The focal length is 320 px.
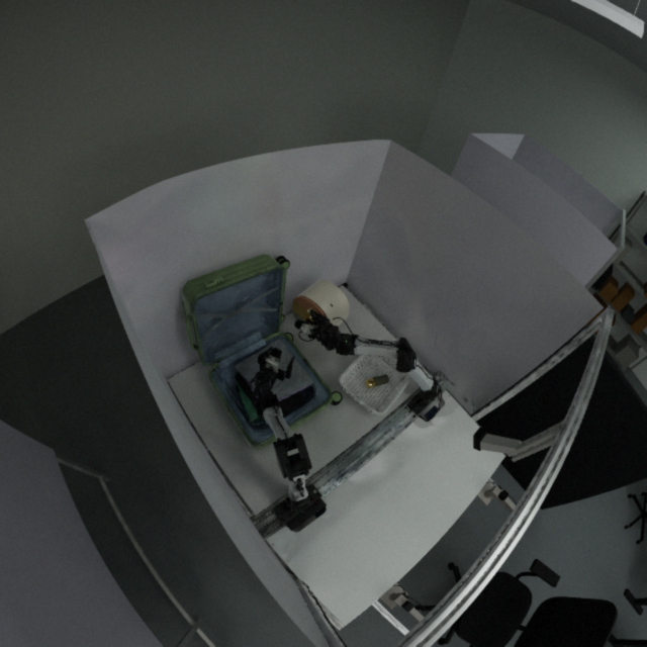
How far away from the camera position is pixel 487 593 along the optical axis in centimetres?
118.4

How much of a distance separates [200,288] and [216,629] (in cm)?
198.0

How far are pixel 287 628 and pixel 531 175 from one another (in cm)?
301.6

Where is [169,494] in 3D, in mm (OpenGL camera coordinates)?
(-985, -1095, -1693)

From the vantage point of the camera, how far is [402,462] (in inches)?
52.43

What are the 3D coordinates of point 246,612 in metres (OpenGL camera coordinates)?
(-0.465, -1.734, -1.345)

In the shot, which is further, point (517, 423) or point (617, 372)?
point (517, 423)

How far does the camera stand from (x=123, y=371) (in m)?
2.103

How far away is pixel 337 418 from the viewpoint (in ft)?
4.684

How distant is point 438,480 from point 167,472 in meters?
1.636

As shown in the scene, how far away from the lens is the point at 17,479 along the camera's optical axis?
26.58 inches

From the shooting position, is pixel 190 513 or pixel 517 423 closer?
pixel 190 513

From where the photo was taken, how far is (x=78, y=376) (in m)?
1.986

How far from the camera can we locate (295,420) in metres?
1.282

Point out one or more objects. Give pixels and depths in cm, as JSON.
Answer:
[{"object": "green suitcase", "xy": [246, 324], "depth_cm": 149.2}, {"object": "white plastic basket", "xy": [382, 362], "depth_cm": 163.7}]

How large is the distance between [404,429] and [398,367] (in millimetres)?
383

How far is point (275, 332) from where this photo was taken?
1.522m

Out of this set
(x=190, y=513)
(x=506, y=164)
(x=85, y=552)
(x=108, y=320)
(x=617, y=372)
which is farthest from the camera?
(x=108, y=320)
